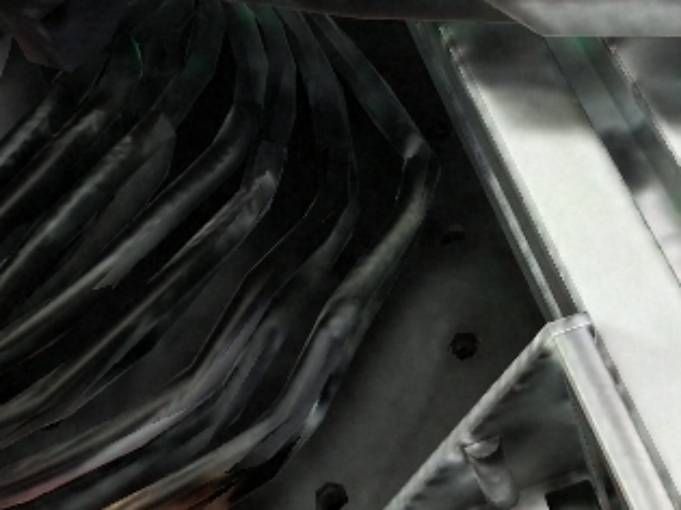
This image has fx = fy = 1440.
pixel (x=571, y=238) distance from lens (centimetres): 21.2
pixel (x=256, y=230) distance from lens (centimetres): 27.9
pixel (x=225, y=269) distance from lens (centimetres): 27.5
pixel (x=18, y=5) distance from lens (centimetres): 22.8
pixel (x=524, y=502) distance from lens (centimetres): 22.6
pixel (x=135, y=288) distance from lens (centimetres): 27.7
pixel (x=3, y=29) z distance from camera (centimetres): 24.9
